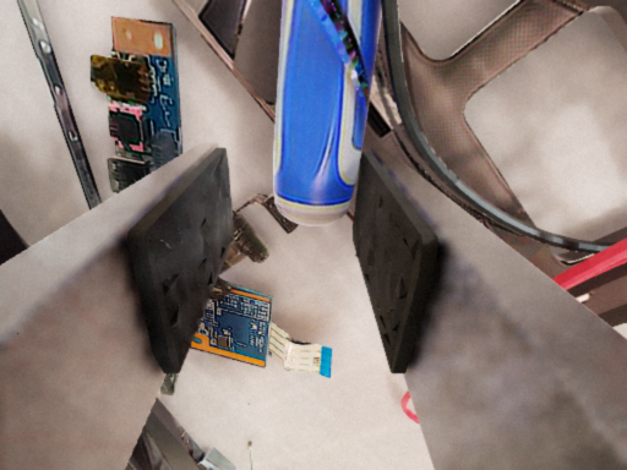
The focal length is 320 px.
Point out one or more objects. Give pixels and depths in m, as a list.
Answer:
- blue circuit board (140, 143): 0.099 m
- blue screwdriver (344, 47): 0.059 m

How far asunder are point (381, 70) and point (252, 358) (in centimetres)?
12.0

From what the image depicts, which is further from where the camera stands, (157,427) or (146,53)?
(157,427)

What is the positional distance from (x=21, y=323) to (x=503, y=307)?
0.119 feet

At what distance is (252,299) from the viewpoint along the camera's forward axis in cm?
12.3

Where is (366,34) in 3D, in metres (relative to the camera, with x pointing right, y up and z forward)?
(0.010, 0.038, 0.060)

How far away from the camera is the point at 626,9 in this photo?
6.3 cm

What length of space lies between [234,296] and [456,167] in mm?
90

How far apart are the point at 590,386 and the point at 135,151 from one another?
0.120 meters

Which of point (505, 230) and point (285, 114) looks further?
point (505, 230)

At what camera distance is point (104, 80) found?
0.091 metres

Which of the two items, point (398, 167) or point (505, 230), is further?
point (505, 230)

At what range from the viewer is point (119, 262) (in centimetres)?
3.4

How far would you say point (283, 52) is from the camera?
0.064 metres

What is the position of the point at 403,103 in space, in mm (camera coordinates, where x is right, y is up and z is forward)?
(19, 27, 66)

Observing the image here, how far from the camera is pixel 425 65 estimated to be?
0.073 meters

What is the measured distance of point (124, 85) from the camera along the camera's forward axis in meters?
0.091

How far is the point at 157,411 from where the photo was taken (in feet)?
0.581
